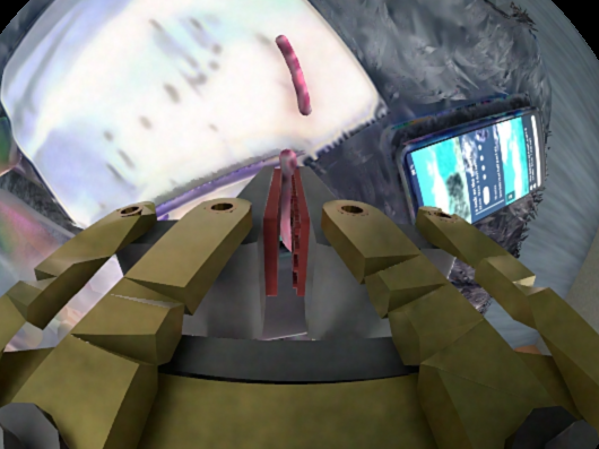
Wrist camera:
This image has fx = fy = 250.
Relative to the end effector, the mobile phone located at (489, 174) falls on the right.
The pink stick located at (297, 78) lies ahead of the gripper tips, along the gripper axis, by 3.2 centimeters.
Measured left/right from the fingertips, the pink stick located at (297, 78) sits 0.6 centimeters right.
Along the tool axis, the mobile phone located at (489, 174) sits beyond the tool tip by 3.6 centimeters.
